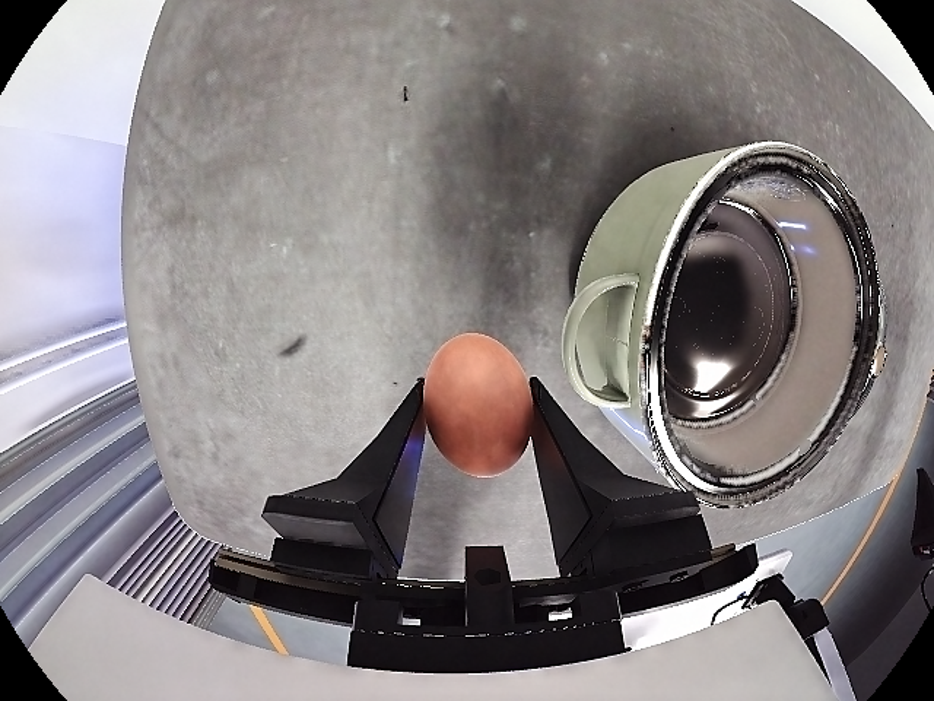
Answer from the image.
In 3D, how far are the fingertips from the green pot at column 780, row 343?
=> approximately 296 millimeters
